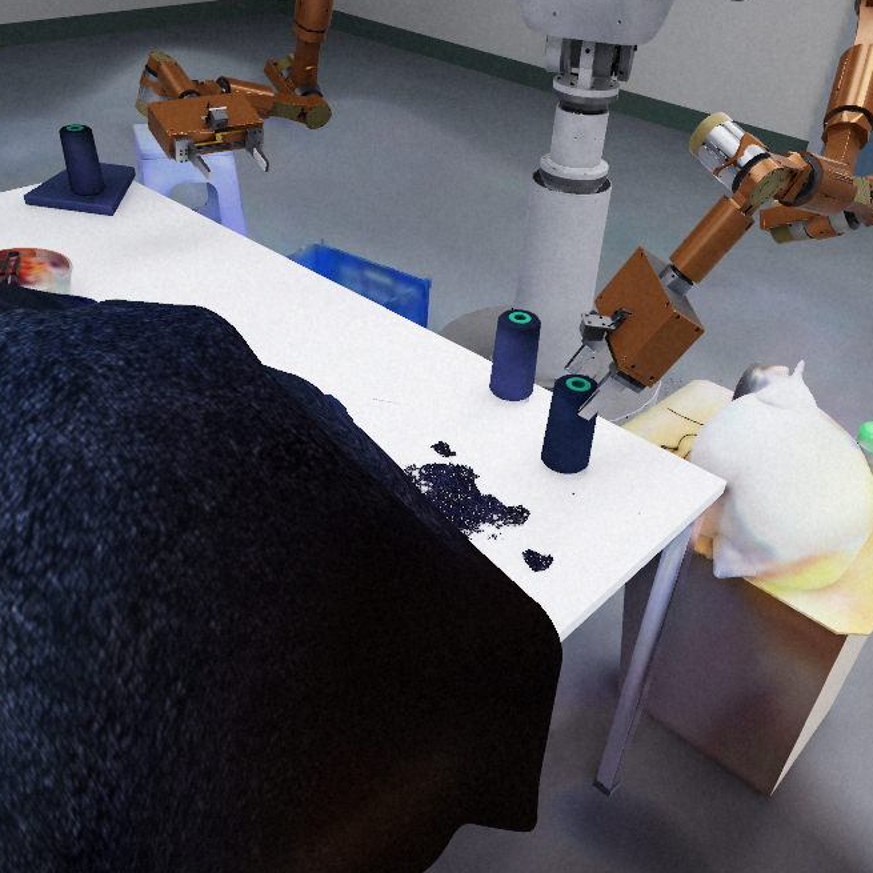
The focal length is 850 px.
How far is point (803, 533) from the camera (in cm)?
104.2
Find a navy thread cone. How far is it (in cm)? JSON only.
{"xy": [520, 360], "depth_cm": 112.7}
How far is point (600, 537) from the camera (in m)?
0.97
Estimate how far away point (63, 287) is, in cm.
127.1
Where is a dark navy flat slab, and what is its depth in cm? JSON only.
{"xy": [55, 193], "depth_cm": 158.4}
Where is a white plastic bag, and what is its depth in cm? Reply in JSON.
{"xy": [769, 524], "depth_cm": 106.1}
